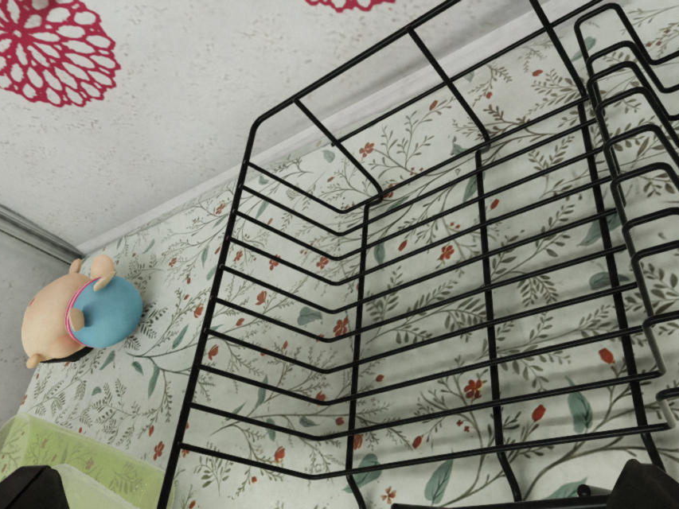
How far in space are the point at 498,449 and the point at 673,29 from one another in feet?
1.035

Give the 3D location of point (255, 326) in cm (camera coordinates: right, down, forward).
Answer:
(-8.1, 6.9, 57.3)

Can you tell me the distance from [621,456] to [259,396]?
30.6cm

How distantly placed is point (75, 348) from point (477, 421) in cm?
52.5

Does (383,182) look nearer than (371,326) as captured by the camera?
No

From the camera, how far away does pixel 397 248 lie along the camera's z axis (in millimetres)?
491

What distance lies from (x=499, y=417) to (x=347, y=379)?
152mm

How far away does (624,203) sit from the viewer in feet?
1.085

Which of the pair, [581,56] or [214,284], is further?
[581,56]

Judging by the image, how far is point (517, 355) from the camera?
335mm

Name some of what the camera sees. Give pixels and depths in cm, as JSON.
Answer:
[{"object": "doll", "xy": [50, 336], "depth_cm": 72.5}, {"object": "black dish rack", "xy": [601, 495], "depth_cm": 18.9}]

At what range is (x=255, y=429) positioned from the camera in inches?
19.73

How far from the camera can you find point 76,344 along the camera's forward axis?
712mm

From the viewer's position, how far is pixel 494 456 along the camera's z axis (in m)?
0.347

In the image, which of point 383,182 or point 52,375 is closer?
point 383,182

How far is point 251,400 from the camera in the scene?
52.3cm

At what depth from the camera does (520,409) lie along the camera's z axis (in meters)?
0.350

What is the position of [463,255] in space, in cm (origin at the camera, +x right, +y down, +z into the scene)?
(9.2, 0.1, 43.8)
